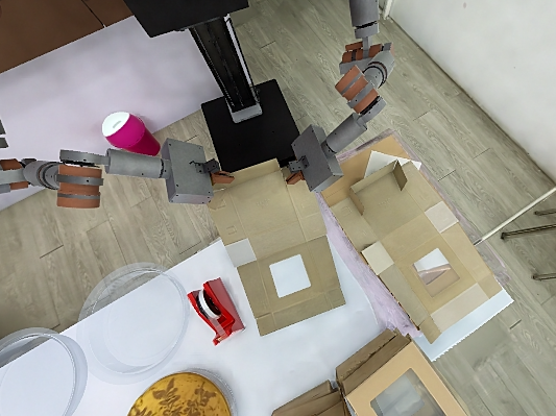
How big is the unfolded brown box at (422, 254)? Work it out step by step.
Real size ≈ 46.4 cm
Endpoints: (363, 178), (468, 313)
Size in pixels = √((468 − 363)² + (313 − 178)²) = 171 px
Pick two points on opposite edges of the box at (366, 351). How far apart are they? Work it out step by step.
Real size ≈ 17.7 cm
Endpoints: (337, 383), (388, 328)
Size in pixels = √((388 − 337)² + (383 − 328)²) = 75 px
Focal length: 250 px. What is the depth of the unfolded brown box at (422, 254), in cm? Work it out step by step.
Distance = focal length × real size ÷ size in pixels = 250 × 46.4 ÷ 171 = 67.8 cm
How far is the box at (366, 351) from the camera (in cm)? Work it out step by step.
Distance = focal length × real size ÷ size in pixels = 250 × 17.7 ÷ 75 = 59.0 cm
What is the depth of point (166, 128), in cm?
185.7
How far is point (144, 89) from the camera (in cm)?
155.0
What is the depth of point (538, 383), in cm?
135.0
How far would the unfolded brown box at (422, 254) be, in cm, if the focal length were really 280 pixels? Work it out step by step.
Distance = focal length × real size ÷ size in pixels = 280 × 46.4 ÷ 171 = 76.0 cm
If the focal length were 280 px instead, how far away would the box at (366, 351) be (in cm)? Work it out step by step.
Distance = focal length × real size ÷ size in pixels = 280 × 17.7 ÷ 75 = 66.1 cm
